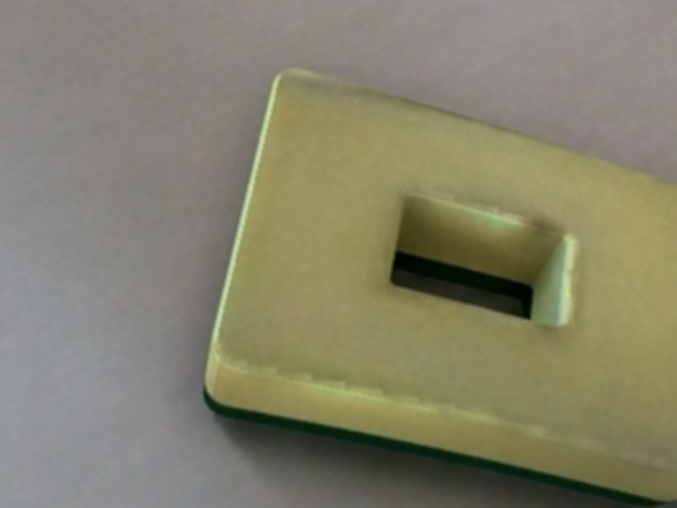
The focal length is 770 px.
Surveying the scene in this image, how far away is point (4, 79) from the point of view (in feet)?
0.591

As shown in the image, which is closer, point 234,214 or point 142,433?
point 142,433

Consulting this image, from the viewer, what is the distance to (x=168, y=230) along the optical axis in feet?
0.548

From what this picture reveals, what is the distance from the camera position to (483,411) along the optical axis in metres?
0.127

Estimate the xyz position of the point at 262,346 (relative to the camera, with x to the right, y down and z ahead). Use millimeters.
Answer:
(-12, 15, 127)

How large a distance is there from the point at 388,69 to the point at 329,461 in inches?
4.11

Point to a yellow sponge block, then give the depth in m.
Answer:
(615, 416), 0.130 m

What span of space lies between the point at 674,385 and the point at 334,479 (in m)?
0.066

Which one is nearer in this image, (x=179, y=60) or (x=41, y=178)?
(x=41, y=178)

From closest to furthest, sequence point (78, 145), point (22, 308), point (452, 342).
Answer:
point (452, 342) < point (22, 308) < point (78, 145)

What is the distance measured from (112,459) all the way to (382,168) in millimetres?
73

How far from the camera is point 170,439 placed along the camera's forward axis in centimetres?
14.4

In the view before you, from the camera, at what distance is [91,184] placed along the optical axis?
170 millimetres

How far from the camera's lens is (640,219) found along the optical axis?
0.507 feet

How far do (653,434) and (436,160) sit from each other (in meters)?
0.066

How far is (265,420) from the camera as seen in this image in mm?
145

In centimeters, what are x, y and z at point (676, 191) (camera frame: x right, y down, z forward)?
(7.2, -1.4, 16.0)

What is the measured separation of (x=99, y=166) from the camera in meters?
0.173
